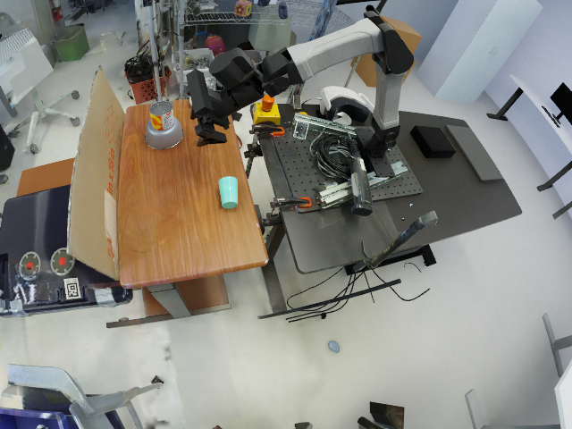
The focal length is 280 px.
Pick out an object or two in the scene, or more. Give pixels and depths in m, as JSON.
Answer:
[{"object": "red basket", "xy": [144, 89], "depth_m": 1.725}, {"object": "grey metallic bowl", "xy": [176, 137], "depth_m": 0.737}, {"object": "white swivel chair", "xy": [25, 56], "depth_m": 0.925}, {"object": "clamp", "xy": [272, 217], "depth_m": 0.750}, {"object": "grey chair", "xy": [35, 396], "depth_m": 0.501}, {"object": "mint-green cup", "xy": [231, 182], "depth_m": 0.672}]

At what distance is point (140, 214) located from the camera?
0.626 metres

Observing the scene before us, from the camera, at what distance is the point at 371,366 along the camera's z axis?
4.173ft

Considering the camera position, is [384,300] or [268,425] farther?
[384,300]

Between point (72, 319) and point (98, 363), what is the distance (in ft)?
0.844

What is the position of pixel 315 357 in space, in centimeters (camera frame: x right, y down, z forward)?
(14.1, 69.3, 125.1)

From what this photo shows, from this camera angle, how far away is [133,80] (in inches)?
65.65

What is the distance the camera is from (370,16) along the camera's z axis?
0.449 metres

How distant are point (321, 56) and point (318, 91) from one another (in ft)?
6.561

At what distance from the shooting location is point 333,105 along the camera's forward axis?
900mm

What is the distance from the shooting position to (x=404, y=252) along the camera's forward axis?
4.918 ft

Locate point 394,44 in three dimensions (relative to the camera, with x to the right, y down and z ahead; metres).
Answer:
(0.209, -0.328, 0.449)

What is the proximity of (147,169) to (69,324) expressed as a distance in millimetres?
1023

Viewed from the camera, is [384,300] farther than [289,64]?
Yes

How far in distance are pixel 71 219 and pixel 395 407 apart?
140.5 cm

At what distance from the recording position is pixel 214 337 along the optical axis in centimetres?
120.3

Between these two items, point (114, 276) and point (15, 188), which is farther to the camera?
point (15, 188)

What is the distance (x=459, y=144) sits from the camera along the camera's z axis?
110.5cm
